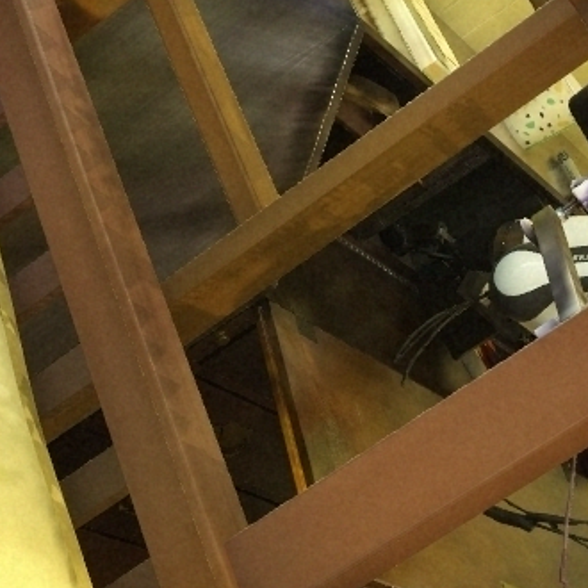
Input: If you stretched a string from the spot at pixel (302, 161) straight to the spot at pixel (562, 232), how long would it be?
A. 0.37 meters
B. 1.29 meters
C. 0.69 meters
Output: A
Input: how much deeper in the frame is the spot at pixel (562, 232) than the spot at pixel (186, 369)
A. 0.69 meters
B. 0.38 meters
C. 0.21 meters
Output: B
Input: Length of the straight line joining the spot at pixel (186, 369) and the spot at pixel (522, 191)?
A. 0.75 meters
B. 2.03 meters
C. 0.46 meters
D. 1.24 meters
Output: D
